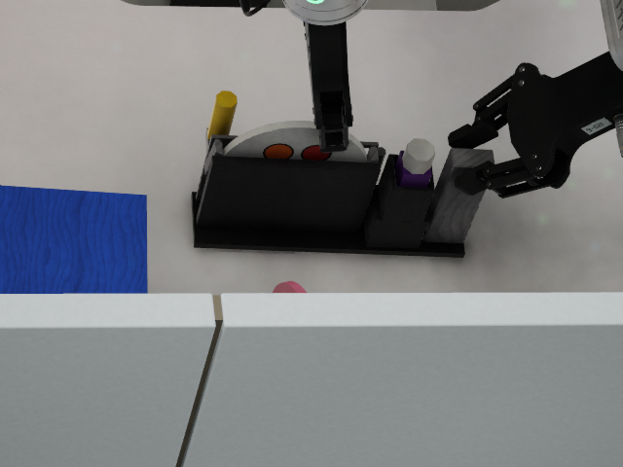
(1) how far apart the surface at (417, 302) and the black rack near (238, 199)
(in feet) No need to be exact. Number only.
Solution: 2
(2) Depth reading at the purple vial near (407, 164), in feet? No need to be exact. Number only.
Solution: 5
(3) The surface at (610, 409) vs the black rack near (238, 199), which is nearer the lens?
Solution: surface at (610, 409)
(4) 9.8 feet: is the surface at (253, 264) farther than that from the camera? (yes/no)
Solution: no
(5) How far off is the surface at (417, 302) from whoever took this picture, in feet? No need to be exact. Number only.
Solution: 4
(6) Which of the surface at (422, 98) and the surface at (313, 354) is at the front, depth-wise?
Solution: surface at (313, 354)
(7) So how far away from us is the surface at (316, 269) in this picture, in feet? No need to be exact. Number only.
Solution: 6
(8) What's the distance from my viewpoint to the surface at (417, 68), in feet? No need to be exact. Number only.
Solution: 6
